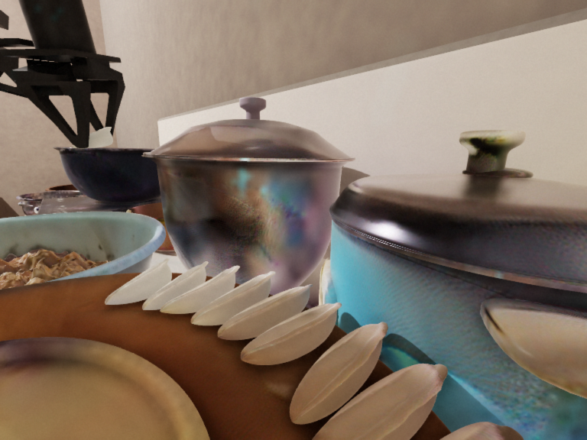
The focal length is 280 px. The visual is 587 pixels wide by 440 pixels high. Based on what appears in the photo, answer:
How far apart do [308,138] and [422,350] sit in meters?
0.30

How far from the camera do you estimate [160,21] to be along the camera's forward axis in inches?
54.13

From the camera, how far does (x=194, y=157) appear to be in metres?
0.32

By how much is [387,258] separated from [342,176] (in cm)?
43.5

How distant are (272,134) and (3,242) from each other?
1.581ft

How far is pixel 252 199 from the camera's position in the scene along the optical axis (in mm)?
348

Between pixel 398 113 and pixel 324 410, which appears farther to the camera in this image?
pixel 398 113

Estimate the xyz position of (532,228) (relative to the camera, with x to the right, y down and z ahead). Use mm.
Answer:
(108, 4, 127)

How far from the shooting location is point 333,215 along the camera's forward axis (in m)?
0.22

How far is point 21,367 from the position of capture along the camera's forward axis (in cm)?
14.0

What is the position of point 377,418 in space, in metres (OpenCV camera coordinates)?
(0.030, 0.072, 0.102)

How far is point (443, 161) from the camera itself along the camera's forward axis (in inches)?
16.67

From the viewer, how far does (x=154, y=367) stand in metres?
0.13

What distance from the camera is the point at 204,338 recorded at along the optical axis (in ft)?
0.56

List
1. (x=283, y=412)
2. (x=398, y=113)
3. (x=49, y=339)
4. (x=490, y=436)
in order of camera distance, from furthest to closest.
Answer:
(x=398, y=113)
(x=49, y=339)
(x=283, y=412)
(x=490, y=436)

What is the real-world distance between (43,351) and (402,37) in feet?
1.88

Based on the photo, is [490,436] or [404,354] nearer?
[490,436]

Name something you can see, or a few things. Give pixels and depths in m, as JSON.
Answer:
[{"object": "domed lid", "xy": [308, 147], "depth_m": 0.370}, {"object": "cooker", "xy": [482, 204], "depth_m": 0.144}, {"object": "raw dumpling", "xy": [101, 138], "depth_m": 0.356}]
